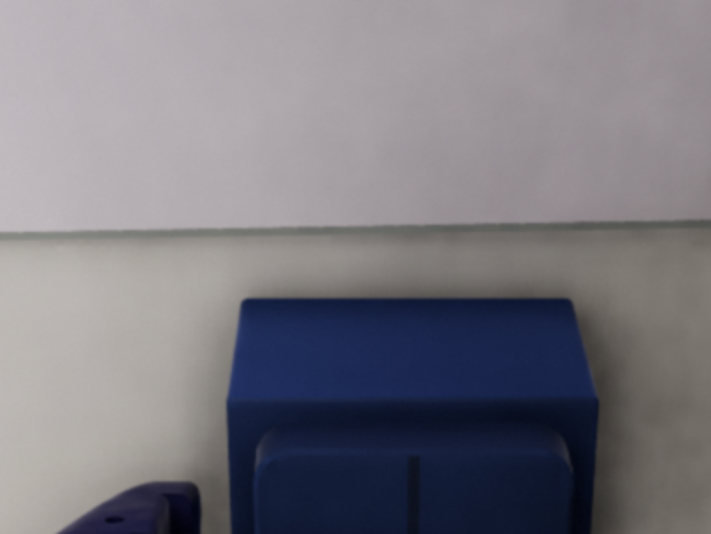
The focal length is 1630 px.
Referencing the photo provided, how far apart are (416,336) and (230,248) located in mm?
20

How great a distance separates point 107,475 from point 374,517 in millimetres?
38

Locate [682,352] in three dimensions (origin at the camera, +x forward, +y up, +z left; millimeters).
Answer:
(156, -8, -31)

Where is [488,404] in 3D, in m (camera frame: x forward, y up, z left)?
(0.136, -0.011, -0.011)

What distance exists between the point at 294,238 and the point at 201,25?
0.89 inches

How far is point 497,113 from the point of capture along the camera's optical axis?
0.472 feet

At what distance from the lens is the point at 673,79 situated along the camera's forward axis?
0.467ft

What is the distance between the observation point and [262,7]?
14.0cm

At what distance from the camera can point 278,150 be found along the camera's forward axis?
0.476 ft

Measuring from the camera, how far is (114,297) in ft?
0.51

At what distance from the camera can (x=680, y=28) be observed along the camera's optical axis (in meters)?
0.14

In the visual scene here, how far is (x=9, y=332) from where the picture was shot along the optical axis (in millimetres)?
156

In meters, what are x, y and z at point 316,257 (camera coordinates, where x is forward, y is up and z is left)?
(0.152, 0.001, 0.004)

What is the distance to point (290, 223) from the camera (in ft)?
0.49

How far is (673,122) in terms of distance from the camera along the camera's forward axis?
14.4cm
